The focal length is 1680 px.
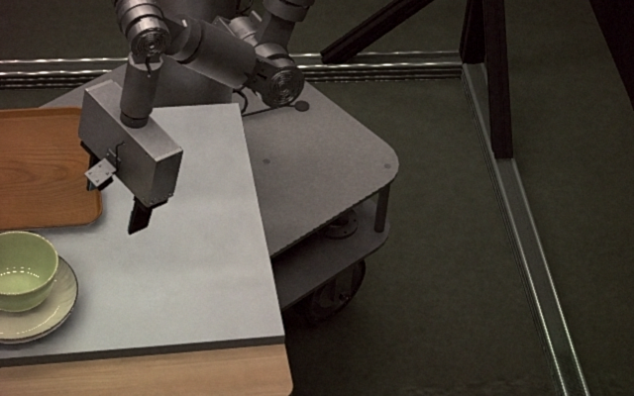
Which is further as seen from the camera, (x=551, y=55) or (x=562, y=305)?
(x=551, y=55)

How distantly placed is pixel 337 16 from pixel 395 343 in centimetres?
99.8

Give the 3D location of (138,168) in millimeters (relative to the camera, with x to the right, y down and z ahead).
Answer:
(-226, -37, 2119)

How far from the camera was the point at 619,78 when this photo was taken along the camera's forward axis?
3842 millimetres

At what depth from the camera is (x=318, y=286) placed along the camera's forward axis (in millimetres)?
2984

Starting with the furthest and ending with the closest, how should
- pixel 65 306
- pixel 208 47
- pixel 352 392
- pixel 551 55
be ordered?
1. pixel 551 55
2. pixel 352 392
3. pixel 65 306
4. pixel 208 47

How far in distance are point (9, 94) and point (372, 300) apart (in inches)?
37.74

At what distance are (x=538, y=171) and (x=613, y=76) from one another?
1.269 feet

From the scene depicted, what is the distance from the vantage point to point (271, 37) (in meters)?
2.240

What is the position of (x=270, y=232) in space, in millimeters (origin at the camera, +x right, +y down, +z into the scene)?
(-78, 58, 2842)

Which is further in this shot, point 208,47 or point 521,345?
point 521,345

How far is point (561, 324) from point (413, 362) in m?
0.296

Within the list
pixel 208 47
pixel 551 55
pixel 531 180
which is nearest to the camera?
pixel 208 47

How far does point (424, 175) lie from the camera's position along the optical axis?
357.1 cm

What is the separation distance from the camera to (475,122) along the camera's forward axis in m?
3.676

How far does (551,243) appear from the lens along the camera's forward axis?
3.454 m

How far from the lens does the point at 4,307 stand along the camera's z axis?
2330mm

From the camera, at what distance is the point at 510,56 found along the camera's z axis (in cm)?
387.1

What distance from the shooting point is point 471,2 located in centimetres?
366.1

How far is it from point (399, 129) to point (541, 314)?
62.1 cm

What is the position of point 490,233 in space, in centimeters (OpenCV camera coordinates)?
(35.8, 7.2, 346.3)

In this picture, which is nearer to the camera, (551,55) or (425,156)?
(425,156)

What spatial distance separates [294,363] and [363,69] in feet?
2.736
